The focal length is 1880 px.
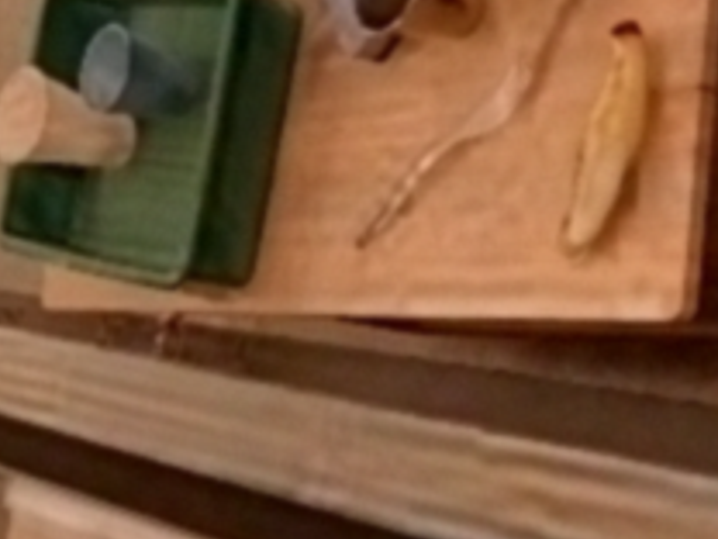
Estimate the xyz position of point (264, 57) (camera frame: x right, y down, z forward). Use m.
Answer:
(-0.074, -0.168, 1.493)

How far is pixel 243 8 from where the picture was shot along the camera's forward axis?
147.6cm

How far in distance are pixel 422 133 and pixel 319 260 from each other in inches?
5.52

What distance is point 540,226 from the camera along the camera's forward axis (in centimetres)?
127.7

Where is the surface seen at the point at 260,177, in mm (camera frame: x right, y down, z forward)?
(-78, -73, 1503)

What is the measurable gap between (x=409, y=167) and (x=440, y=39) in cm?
9.6

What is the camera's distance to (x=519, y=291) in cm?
128.3

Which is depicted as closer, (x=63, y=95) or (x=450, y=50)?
(x=450, y=50)

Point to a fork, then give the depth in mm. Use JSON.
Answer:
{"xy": [505, 95], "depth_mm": 1318}

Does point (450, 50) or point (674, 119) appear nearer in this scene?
point (674, 119)

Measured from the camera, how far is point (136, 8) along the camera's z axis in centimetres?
172.5

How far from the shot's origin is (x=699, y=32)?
3.924 ft

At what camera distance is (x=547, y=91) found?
1.292 m

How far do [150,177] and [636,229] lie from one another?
1.889ft

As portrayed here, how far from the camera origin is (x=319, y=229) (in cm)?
146.3

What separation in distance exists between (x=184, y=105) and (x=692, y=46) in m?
0.545

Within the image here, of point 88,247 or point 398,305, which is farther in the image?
point 88,247

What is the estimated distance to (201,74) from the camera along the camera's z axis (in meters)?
1.621
